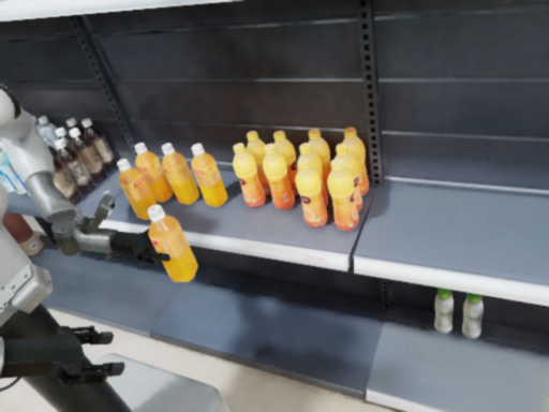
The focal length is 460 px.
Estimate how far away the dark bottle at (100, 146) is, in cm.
170.0
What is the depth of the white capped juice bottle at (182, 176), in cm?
142.0
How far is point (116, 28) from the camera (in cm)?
137.0
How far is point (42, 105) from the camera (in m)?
1.767
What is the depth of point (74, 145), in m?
1.632
